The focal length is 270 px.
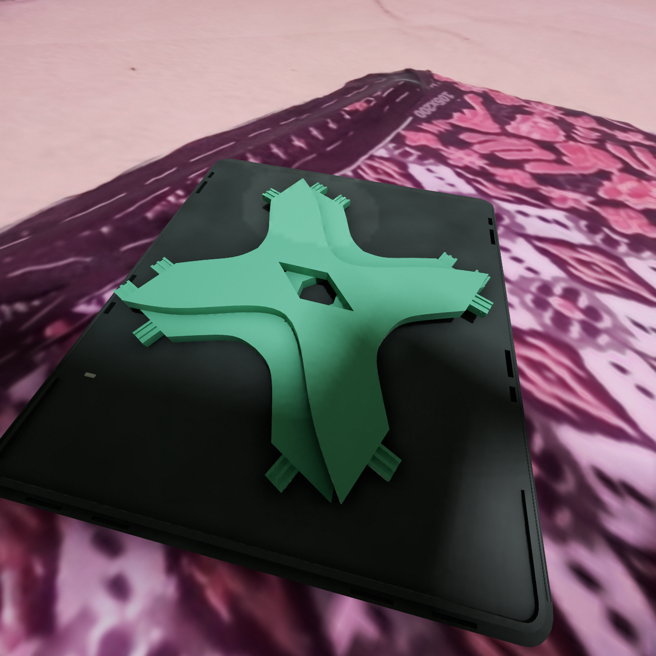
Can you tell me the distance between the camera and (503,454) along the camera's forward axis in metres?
0.11

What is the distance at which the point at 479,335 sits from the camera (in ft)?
0.44

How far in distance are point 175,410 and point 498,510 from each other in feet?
0.43

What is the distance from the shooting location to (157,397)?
114 mm

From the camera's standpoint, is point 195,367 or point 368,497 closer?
point 368,497

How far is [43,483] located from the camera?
3.82 inches

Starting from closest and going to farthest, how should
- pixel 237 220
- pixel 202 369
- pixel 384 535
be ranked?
pixel 384 535, pixel 202 369, pixel 237 220

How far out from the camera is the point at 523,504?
9.9 centimetres

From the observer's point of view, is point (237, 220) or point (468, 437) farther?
point (237, 220)

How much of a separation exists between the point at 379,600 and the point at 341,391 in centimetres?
6.6

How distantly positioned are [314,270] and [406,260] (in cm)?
5.3

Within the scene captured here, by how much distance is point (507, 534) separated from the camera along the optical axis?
3.70 inches

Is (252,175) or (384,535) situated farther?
(252,175)

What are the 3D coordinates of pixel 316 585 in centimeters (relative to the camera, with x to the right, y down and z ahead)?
(-0.4, 8.2, 8.6)

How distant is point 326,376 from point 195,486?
0.204ft

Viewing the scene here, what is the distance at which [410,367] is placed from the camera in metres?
0.12

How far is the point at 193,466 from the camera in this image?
101 mm

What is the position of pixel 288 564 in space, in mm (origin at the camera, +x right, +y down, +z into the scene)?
(-13, 77, 87)

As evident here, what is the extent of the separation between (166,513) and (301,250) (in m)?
0.12

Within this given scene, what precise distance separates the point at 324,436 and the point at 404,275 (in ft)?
0.28

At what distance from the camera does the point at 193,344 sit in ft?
0.41

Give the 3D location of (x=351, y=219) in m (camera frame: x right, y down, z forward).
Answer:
(0.016, -0.071, 0.174)

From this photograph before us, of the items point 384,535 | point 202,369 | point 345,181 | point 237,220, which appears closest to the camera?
point 384,535
